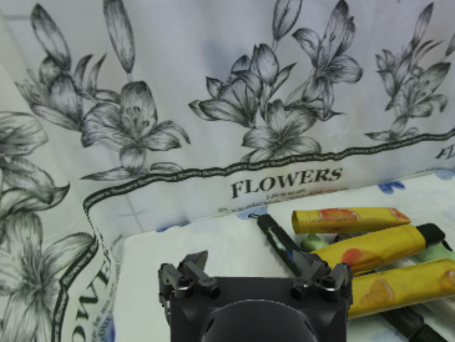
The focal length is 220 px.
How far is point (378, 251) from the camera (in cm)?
35.7
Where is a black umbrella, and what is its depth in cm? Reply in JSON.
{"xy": [434, 239], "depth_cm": 38.0}
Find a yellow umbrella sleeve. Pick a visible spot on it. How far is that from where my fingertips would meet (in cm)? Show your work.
Where the fingertips would meet: at (249, 251), depth ≈ 23.1 cm
Yellow umbrella sleeve: at (317, 224), depth ≈ 41.3 cm
Ahead = object depth − fingertip depth = 41.3 − 23.1 = 18.2 cm
Right of the fingertips ≈ 14.6 cm
Down from the fingertips ≈ 0.1 cm
Straight-line distance = √(ahead² + right² + down²) = √(18.2² + 14.6² + 0.1²) = 23.3 cm
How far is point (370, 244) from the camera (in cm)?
36.6
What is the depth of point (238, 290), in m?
0.123
